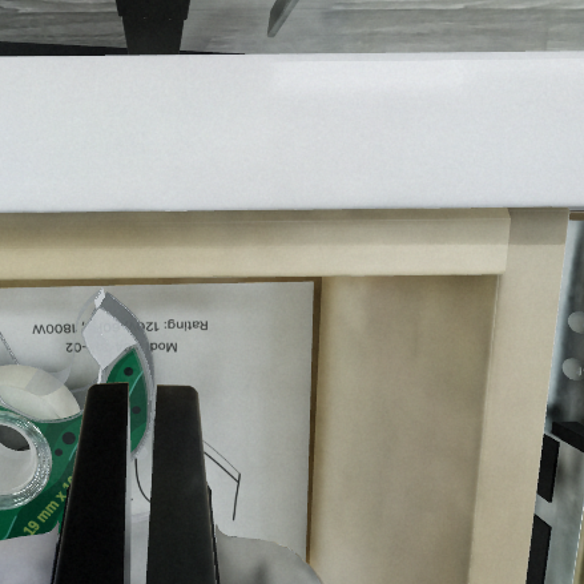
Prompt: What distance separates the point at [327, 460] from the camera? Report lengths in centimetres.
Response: I'd estimate 17.0 centimetres.

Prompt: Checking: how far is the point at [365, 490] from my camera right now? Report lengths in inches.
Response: Somewhere near 5.7 inches.

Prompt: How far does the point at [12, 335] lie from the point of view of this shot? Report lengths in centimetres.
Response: 13.0 centimetres or so.

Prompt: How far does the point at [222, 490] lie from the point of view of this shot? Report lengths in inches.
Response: The camera is 6.7 inches from the point at [222, 490].

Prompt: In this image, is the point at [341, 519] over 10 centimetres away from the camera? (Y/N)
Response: Y

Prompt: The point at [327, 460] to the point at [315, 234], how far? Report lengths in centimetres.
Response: That's roughly 11.5 centimetres.

